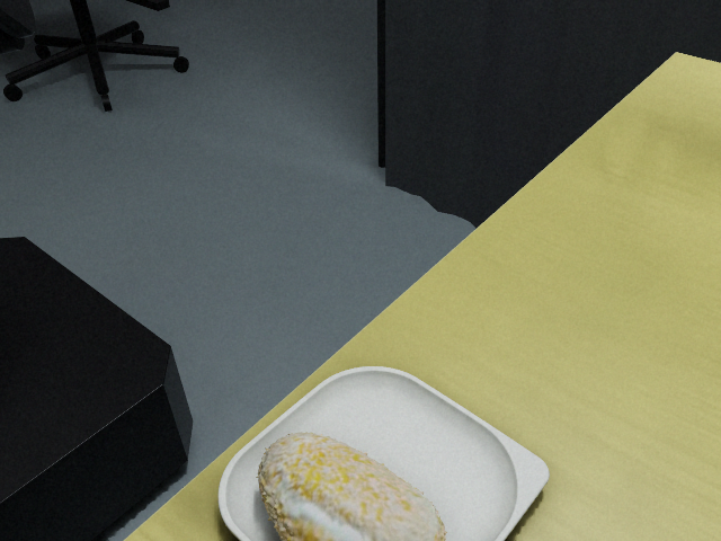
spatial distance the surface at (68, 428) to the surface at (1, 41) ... 0.571 m
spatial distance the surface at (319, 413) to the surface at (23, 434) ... 0.786 m
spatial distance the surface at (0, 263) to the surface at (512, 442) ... 1.239 m
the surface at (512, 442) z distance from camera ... 0.394 m
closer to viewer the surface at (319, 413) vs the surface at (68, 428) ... The surface at (319, 413)
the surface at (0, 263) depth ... 1.341 m
